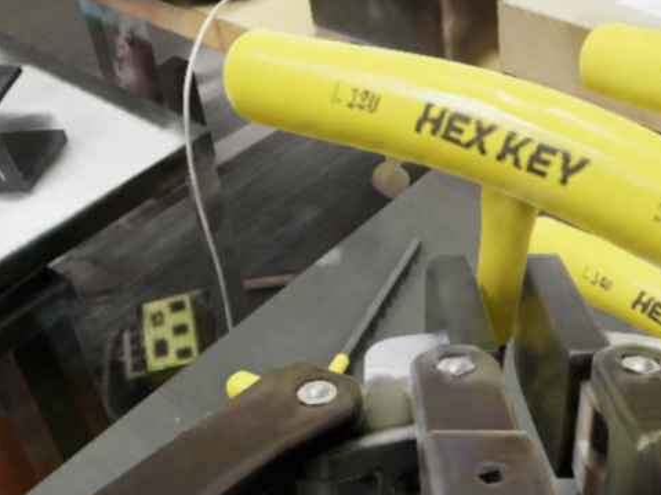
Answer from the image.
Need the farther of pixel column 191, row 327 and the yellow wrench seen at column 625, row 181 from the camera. pixel column 191, row 327
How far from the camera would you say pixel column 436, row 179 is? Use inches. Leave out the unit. 20.4
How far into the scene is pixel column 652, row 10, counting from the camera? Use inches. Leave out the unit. 19.5
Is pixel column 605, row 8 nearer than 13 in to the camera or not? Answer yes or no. No.
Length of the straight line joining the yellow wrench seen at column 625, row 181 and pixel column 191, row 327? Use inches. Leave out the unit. 50.5
